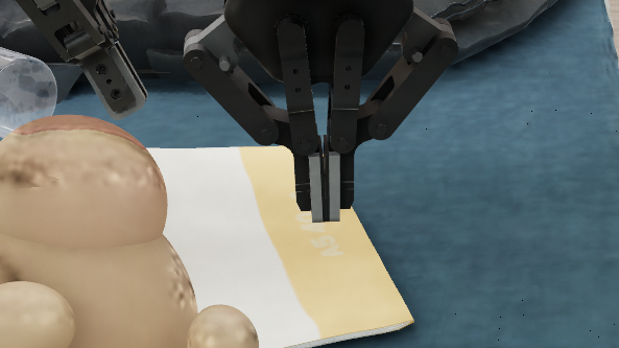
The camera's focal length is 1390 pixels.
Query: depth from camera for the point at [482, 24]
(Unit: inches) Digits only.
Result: 38.1
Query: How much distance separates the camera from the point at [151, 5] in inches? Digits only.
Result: 37.5
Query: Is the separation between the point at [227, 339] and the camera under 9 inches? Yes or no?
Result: no
